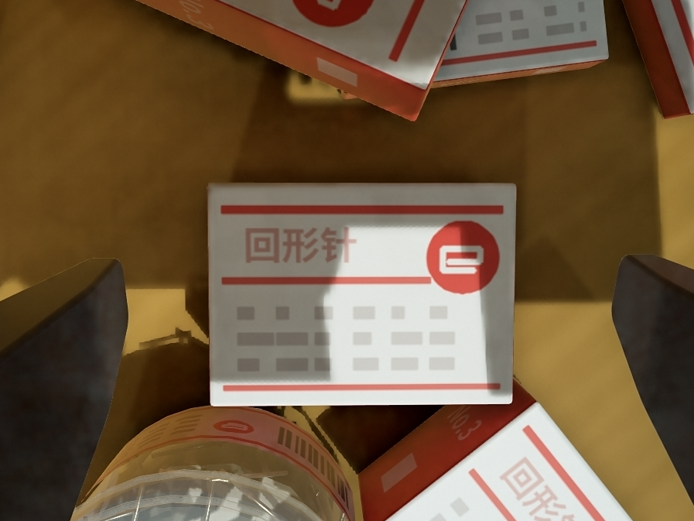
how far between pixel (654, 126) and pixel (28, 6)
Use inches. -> Best guess: 5.1 in.
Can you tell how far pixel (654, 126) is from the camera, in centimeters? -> Approximately 15.8 cm.
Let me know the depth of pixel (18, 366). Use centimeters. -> Depth: 7.6 cm.
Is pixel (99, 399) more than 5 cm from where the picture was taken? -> Yes.
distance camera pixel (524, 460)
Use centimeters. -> Roughly 13.3 cm.
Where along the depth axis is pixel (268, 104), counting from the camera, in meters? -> Approximately 0.155 m.
